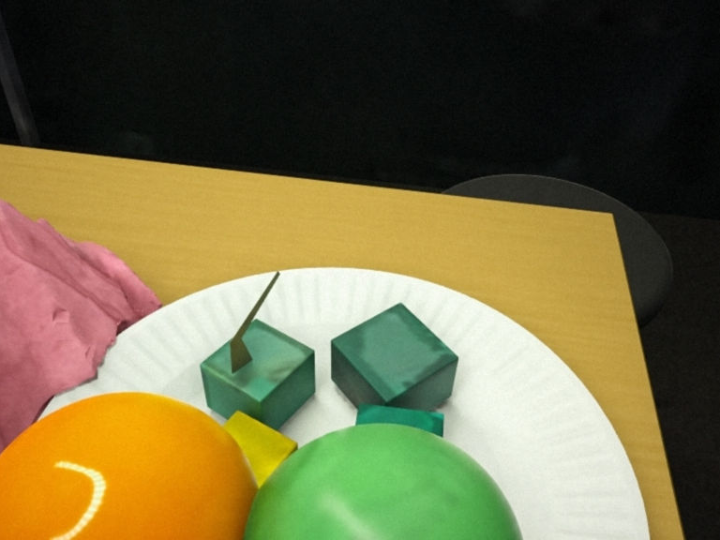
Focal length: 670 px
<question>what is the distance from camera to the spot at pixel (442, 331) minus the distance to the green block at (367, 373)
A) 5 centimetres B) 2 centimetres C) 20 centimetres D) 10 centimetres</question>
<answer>A)</answer>
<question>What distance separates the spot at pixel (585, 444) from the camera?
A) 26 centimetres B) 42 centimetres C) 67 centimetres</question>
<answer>A)</answer>
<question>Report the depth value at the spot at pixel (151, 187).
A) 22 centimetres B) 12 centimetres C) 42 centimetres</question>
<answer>C)</answer>
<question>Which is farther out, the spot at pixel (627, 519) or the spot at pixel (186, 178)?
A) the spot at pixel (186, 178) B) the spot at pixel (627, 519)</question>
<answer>A)</answer>
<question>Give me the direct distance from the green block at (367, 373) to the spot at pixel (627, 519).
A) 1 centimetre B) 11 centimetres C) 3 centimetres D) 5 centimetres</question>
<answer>B)</answer>
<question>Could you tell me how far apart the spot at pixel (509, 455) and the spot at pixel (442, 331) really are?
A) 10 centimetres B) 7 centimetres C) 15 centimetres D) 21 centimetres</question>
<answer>B)</answer>
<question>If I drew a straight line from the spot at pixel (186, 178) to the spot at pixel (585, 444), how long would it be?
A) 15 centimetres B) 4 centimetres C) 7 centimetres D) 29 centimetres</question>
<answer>D)</answer>
